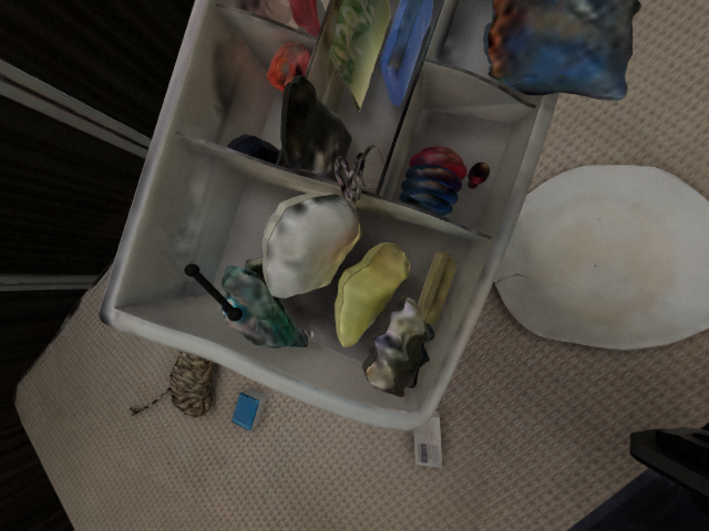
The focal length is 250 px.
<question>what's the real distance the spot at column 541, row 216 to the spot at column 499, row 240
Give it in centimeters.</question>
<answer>24.0</answer>
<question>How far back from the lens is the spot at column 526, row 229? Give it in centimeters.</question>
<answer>28.4</answer>
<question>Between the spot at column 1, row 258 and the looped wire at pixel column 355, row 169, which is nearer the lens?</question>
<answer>looped wire at pixel column 355, row 169</answer>
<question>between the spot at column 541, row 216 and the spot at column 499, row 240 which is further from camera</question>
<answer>spot at column 541, row 216</answer>
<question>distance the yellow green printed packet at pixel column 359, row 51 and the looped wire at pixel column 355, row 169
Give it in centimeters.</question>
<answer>7.2</answer>
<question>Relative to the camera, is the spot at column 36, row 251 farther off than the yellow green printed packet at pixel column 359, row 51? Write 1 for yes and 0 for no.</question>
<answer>1</answer>
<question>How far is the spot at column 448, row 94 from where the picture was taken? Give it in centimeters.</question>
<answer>11.2</answer>
